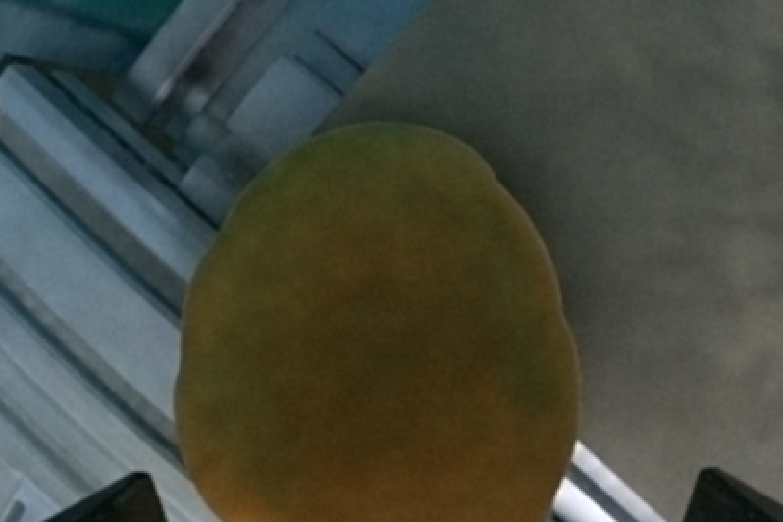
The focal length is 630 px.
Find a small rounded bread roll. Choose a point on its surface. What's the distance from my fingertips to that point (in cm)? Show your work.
Where the fingertips would meet: at (425, 510), depth ~ 9.3 cm
Small rounded bread roll: at (334, 450), depth ~ 9.1 cm
Ahead = object depth - fingertip depth = 9.1 - 9.3 = -0.2 cm
Right of the fingertips ~ -1.4 cm
Down from the fingertips ~ -1.0 cm
Total distance = sqrt(ahead**2 + right**2 + down**2) = sqrt((-0.2)**2 + (-1.4)**2 + (-1.0)**2) = 1.7 cm
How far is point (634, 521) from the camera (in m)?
0.161
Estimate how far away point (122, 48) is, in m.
0.167
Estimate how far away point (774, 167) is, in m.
0.114
